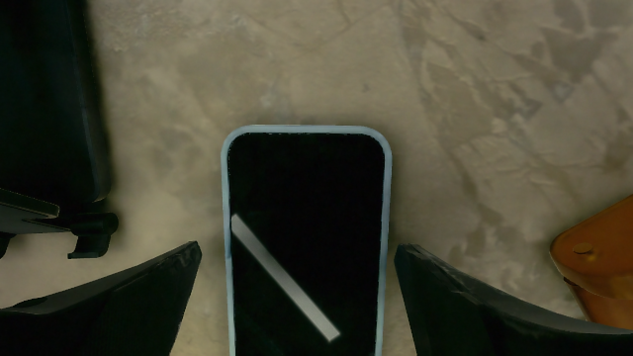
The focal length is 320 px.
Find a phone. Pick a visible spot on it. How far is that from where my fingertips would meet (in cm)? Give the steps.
Where the fingertips would meet: at (303, 235), depth ≈ 14.4 cm
Phone: at (271, 178), depth ≈ 14.1 cm
Ahead = object depth − fingertip depth = 14.1 − 14.4 = -0.3 cm
Right of the fingertips ≈ -1.4 cm
Down from the fingertips ≈ -2.6 cm
Total distance = √(ahead² + right² + down²) = √((-0.3)² + (-1.4)² + (-2.6)²) = 3.0 cm
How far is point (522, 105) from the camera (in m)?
0.144
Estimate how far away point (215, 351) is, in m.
0.173
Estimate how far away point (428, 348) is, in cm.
11.1
